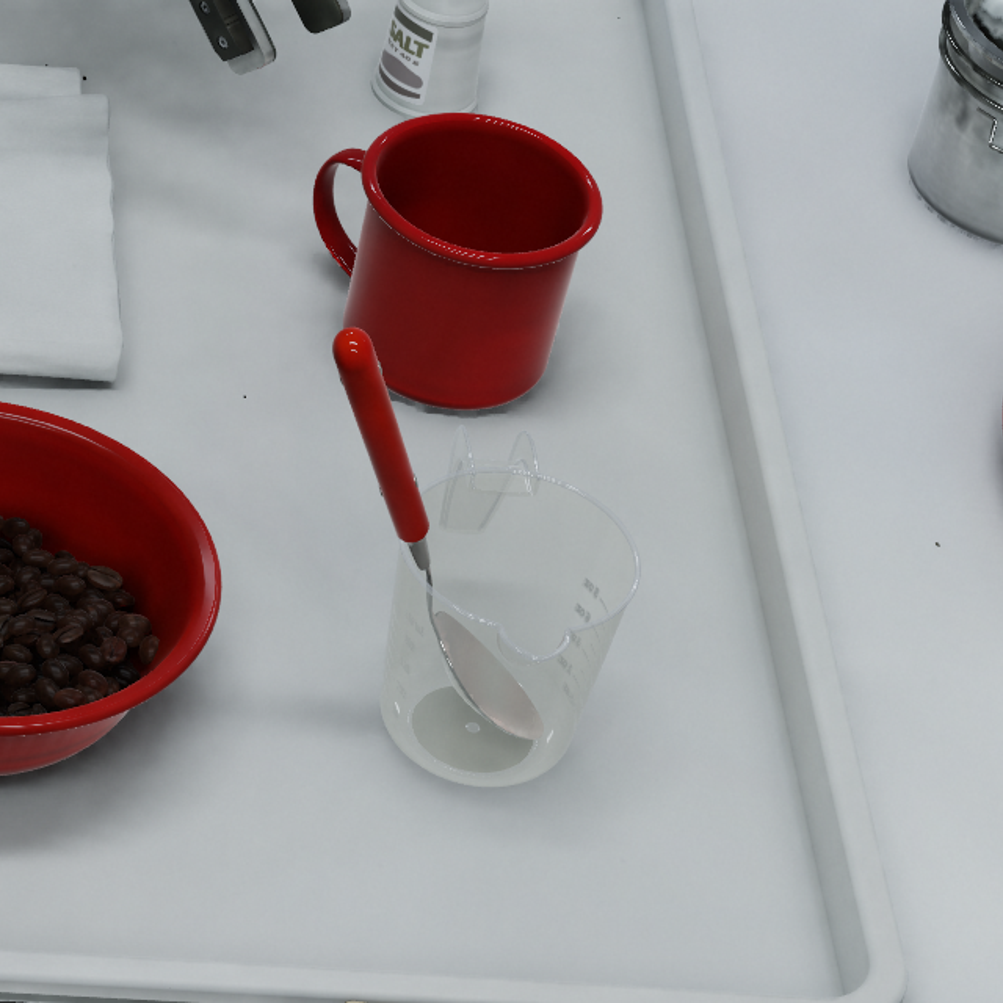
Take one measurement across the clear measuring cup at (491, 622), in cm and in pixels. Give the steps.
Real span: about 10.9 cm
Opposite edges: (428, 770), (554, 478)
Span in the image = sqrt((554 - 428)^2 + (770 - 478)^2) = 318 px
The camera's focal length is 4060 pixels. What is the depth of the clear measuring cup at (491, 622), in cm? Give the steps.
Distance from the camera = focal length * real span / span in the image = 4060 * 10.9 / 318 = 139.2 cm
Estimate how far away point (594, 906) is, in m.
1.357
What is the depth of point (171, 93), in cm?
165.1
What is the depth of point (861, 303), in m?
1.657
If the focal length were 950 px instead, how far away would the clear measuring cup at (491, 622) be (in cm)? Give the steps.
Distance from the camera = focal length * real span / span in the image = 950 * 10.9 / 318 = 32.6 cm
